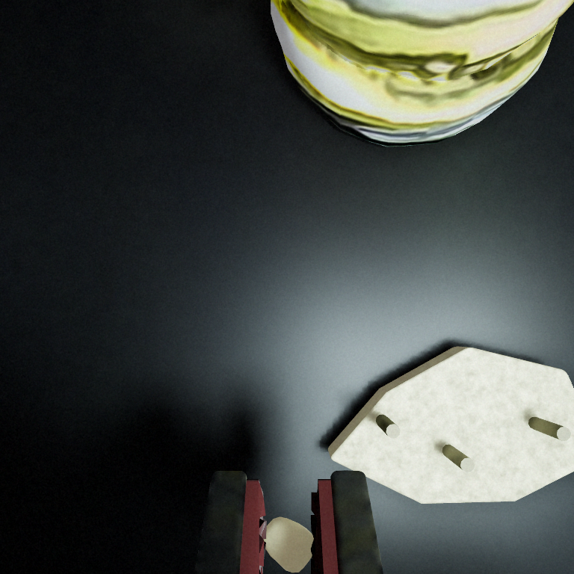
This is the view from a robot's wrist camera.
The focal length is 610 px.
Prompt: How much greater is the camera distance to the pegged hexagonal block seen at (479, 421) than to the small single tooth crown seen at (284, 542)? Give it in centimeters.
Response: 4.3 cm

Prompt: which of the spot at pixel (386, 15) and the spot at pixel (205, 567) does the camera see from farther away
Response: The spot at pixel (386, 15)

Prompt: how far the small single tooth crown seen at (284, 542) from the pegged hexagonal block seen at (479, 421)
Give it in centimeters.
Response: 6.3 cm

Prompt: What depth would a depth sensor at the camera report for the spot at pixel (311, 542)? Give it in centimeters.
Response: 9.9 cm

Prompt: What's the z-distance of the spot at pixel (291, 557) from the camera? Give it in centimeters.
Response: 9.8 cm

